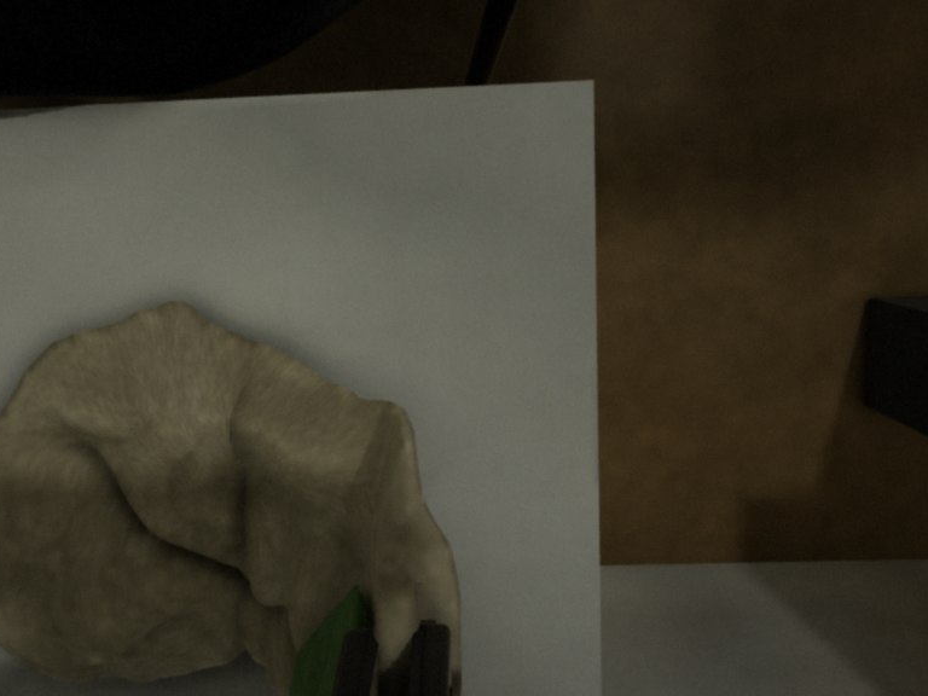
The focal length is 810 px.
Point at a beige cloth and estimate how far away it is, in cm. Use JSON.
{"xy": [123, 492], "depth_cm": 24.5}
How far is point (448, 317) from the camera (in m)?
0.25
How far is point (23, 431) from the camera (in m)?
0.25
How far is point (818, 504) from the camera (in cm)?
100.8
